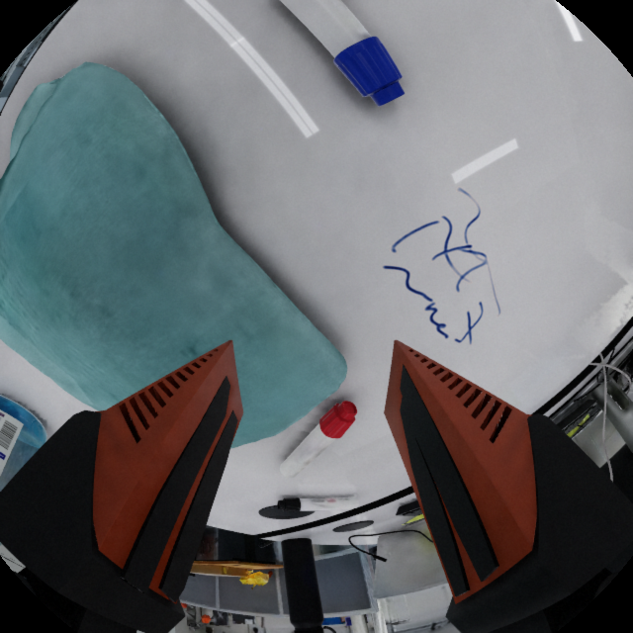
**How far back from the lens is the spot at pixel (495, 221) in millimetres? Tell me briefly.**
Around 131 millimetres.

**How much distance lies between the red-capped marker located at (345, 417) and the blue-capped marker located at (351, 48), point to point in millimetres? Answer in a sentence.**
The distance is about 204 millimetres.

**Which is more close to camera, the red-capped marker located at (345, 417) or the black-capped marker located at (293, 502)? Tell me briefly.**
the red-capped marker

